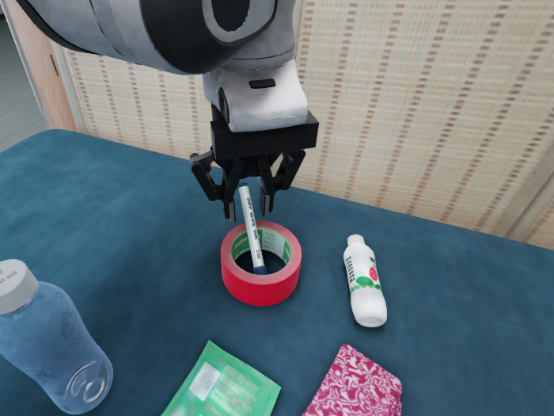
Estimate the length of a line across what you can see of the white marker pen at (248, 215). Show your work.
True span ~ 11.0 cm
Edge pixels: (242, 183), (259, 266)
Span in pixels = sqrt((259 - 242)**2 + (266 - 183)**2) = 85 px
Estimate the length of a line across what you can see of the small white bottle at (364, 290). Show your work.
True span ~ 10.1 cm
Edge pixels: (353, 242), (373, 327)
Span in pixels = sqrt((373 - 353)**2 + (327 - 242)**2) = 87 px
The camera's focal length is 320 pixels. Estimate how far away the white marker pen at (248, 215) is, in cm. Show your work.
Depth = focal length * true span / span in pixels = 320 * 11.0 / 85 = 41.4 cm
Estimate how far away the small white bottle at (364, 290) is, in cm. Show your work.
Depth = focal length * true span / span in pixels = 320 * 10.1 / 87 = 37.1 cm
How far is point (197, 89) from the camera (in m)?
0.630
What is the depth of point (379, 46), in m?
0.494
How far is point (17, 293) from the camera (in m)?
0.209
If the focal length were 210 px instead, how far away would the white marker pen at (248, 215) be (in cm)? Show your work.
Depth = focal length * true span / span in pixels = 210 * 11.0 / 85 = 27.2 cm
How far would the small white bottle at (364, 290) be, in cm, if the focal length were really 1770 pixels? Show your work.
Depth = focal length * true span / span in pixels = 1770 * 10.1 / 87 = 205.5 cm
